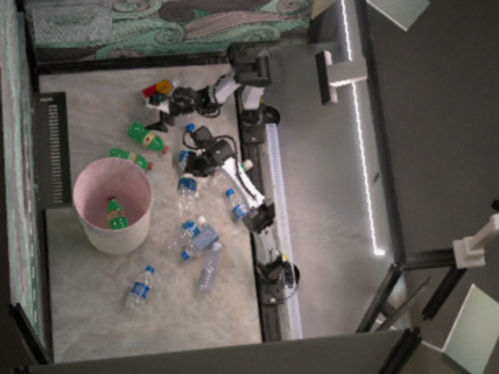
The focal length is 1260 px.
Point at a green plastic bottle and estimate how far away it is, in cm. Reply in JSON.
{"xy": [147, 139], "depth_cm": 445.2}
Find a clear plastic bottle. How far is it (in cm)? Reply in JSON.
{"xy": [145, 283], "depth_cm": 427.2}
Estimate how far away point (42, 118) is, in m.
4.132
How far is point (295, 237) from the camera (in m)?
4.435
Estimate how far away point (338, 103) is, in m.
4.633
